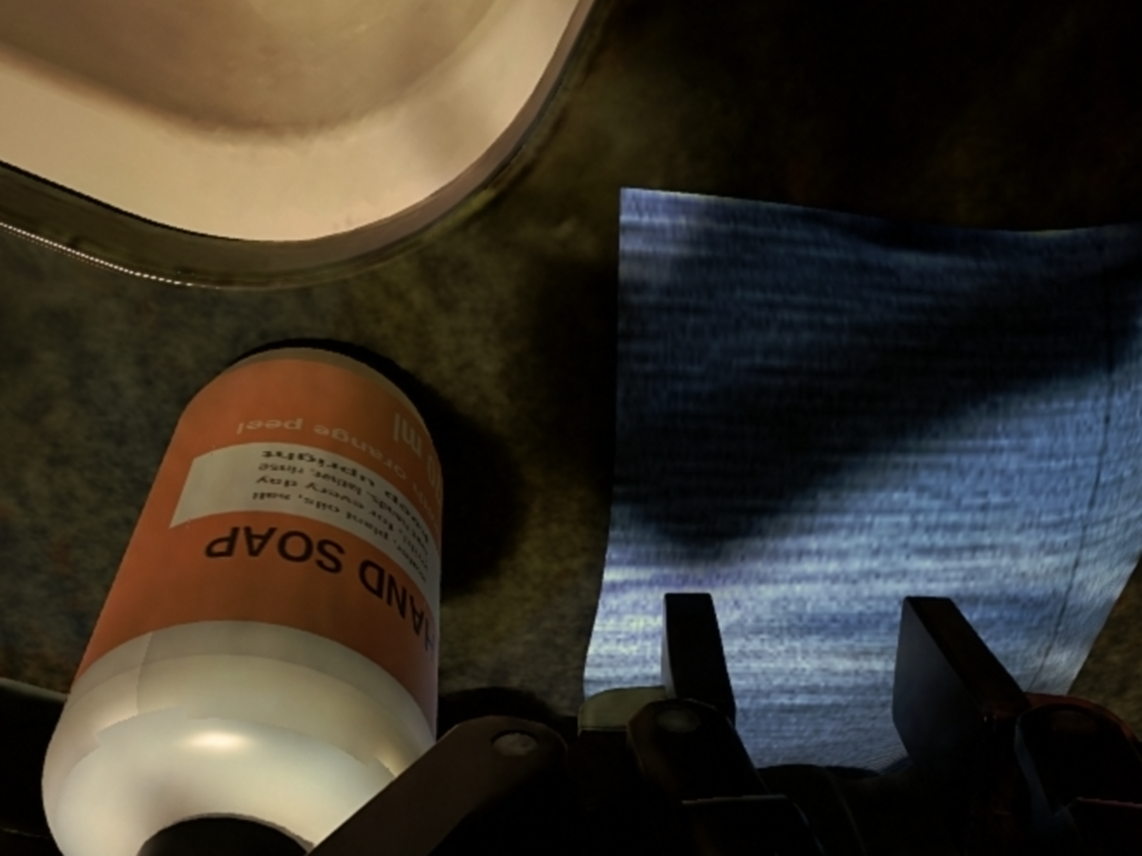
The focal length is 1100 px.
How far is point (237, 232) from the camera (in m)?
0.27
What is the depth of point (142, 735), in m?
0.17
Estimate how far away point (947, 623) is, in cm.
15.5
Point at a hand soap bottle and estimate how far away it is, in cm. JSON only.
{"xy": [177, 715], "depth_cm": 16.6}
